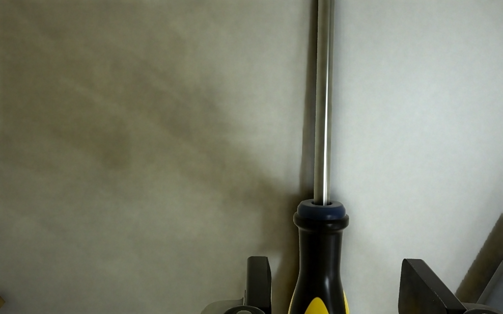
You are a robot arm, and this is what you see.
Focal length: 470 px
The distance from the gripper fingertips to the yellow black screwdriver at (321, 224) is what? 0.028 metres
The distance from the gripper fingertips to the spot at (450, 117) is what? 0.091 metres
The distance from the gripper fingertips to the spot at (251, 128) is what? 0.073 metres
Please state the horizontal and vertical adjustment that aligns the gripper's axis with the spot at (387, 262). right 0.034 metres and down 0.014 metres
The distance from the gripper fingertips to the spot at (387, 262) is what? 0.060 metres
